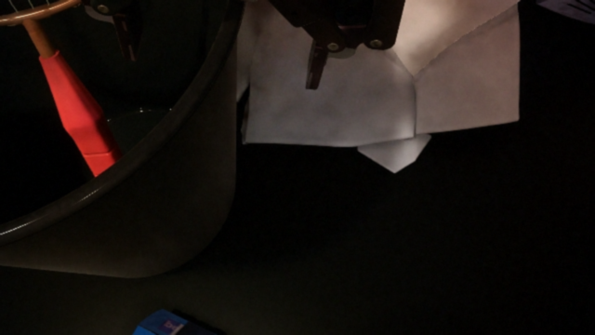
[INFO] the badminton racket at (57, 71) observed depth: 35.0 centimeters
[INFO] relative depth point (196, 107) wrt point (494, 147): -27.1 centimeters
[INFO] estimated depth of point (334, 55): 26.3 centimeters
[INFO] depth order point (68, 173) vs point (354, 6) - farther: point (68, 173)
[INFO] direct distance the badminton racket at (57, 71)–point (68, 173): 20.2 centimeters
